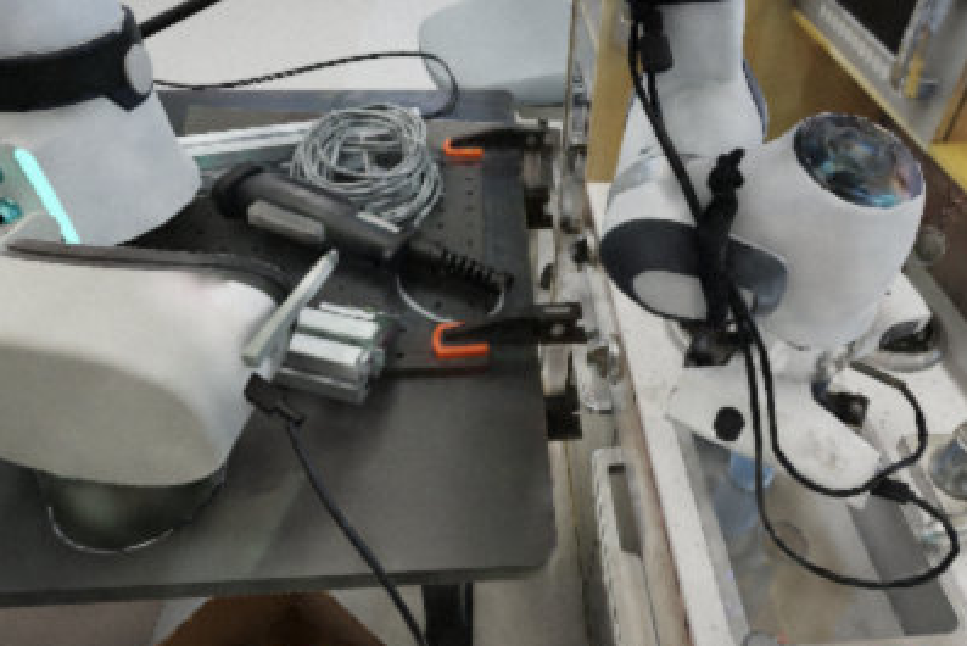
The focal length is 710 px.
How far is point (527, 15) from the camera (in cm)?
163.8
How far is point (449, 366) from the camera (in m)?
0.490
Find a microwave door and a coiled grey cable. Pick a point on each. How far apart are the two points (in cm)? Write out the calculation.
Microwave door: at (887, 3), depth ~ 65.6 cm
Coiled grey cable: at (412, 162), depth ~ 63.8 cm
Difference in the image plane ~ 46.2 cm
Depth difference = 65.6 - 63.8 = 1.8 cm
Straight-line distance = sqrt(difference in the image plane**2 + depth difference**2) = sqrt(46.2**2 + 1.8**2) = 46.2 cm
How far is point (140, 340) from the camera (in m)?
0.303
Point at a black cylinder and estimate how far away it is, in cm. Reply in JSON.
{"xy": [298, 218], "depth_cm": 55.9}
